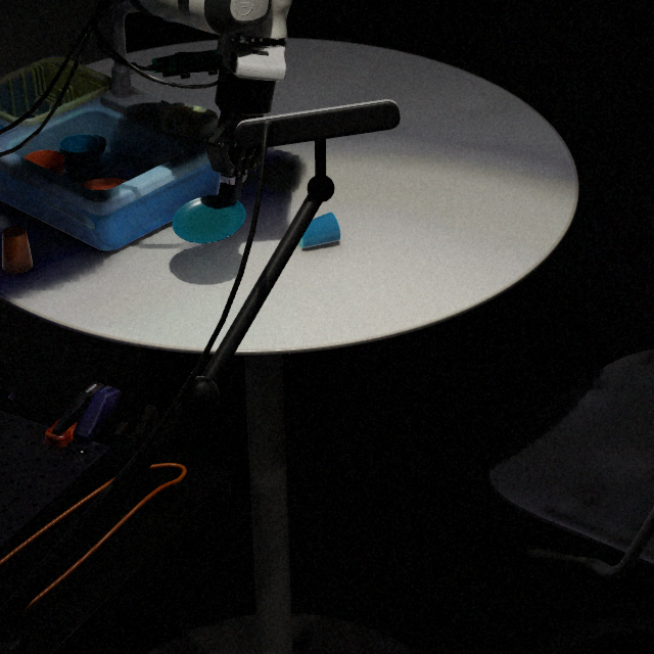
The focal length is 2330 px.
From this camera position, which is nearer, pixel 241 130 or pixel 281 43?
pixel 241 130

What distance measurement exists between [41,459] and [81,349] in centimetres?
163.7

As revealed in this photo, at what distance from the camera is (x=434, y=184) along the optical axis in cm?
327.0

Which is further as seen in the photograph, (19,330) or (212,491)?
(19,330)

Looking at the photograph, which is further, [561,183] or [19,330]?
[19,330]

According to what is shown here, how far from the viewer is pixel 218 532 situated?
4.315 meters

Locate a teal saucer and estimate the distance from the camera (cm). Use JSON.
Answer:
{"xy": [198, 219], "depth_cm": 304.5}

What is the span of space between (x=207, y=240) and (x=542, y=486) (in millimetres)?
565

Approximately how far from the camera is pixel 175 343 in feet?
9.610

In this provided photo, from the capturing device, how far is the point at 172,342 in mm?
2931

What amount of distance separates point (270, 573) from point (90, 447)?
910 mm

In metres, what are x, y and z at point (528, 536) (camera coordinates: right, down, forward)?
(0.371, 0.386, 4.295)

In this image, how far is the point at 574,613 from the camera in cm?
410.6

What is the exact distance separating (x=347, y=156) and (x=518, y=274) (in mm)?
396

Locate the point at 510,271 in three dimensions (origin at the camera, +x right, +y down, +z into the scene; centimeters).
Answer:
(24.1, -7.3, 306.9)

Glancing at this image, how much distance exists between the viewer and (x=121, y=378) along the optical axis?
4533 mm

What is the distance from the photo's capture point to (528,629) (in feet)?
13.351

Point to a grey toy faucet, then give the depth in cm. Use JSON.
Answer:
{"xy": [134, 109], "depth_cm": 322.4}

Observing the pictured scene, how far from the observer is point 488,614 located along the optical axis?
4.106m
